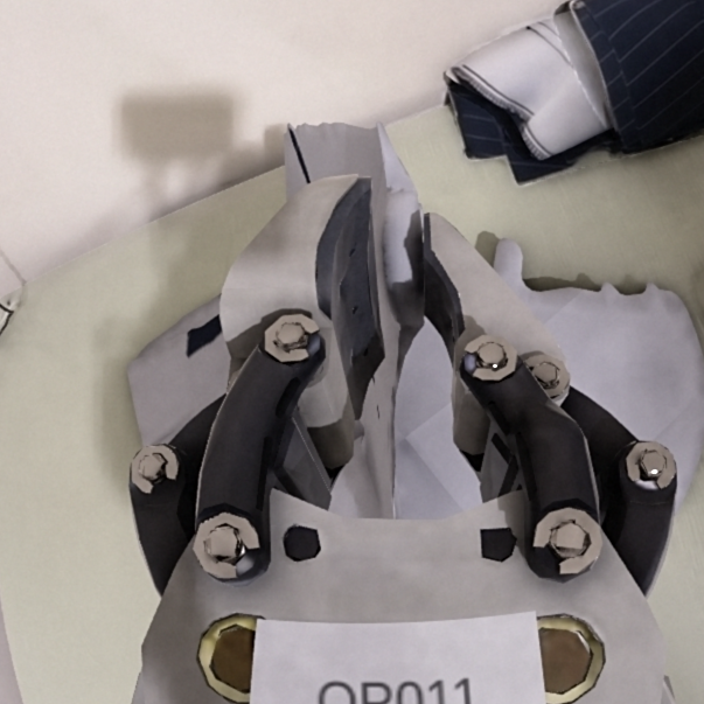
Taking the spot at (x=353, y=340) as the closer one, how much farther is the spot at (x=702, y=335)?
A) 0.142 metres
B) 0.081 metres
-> A)
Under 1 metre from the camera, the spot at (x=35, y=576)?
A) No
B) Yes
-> B)
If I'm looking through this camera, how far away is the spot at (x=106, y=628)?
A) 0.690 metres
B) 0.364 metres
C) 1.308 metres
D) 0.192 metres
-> B)
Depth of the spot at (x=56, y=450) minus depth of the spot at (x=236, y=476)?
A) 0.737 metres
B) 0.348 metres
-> B)
